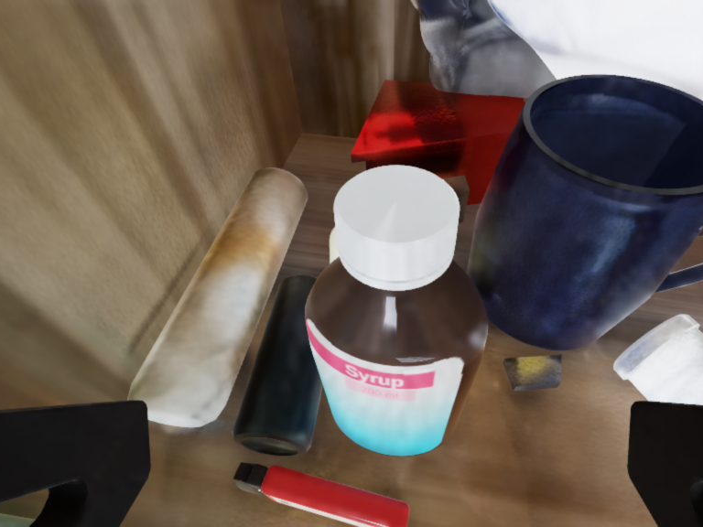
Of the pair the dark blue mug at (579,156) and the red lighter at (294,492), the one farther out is the dark blue mug.
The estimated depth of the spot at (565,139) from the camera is 197 millimeters.
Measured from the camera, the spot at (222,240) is 239 millimeters away.
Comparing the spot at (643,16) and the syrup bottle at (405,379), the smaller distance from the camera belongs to the syrup bottle at (405,379).
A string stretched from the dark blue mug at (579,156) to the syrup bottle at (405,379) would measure 166 millimeters.
